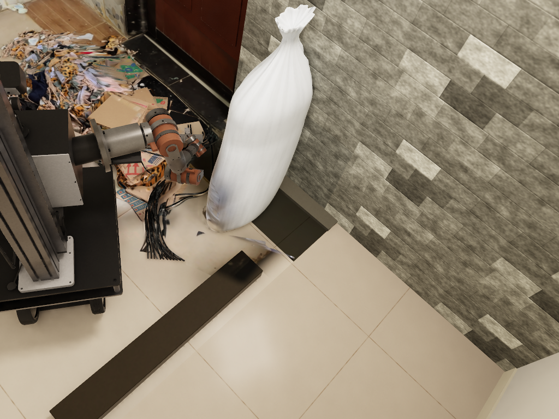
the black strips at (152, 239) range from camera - 2.11 m.
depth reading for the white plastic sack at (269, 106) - 1.81 m.
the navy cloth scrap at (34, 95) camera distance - 2.30 m.
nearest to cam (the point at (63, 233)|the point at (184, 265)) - The point at (63, 233).
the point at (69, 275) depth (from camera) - 1.58 m.
